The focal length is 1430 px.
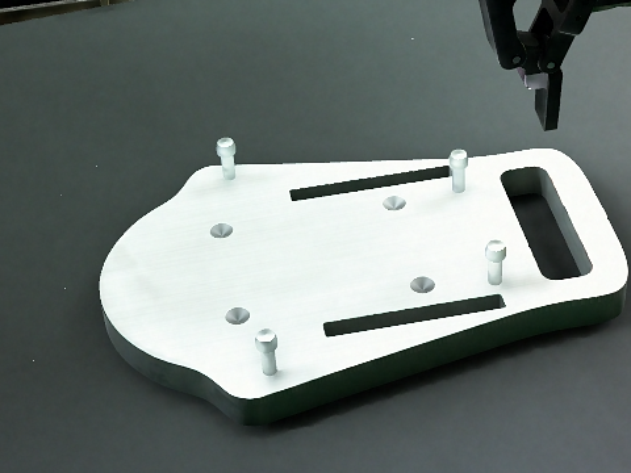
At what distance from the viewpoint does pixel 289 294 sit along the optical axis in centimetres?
75.8

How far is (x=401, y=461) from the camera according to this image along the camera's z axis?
0.695 metres

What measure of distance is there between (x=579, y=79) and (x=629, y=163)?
91 mm

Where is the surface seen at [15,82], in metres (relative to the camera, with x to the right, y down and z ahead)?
(-0.202, -0.104, 0.962)

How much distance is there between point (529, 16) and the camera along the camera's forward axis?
3.228 feet

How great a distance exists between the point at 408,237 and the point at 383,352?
3.51 inches

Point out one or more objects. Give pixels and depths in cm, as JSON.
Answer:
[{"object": "white plate", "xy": [392, 242], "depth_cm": 78.5}]

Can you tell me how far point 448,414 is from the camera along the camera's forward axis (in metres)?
0.716

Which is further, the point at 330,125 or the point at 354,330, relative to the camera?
the point at 330,125

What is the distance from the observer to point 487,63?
944mm

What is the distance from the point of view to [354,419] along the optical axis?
717mm

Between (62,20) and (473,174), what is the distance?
1.155ft

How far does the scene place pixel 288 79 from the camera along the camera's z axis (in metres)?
0.945

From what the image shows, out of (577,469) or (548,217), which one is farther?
(548,217)

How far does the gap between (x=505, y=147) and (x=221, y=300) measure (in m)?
0.222

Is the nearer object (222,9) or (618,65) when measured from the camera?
(618,65)

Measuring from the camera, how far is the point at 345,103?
921 millimetres

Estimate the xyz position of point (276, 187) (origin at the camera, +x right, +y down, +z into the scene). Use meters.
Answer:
(-0.022, -0.029, 0.827)
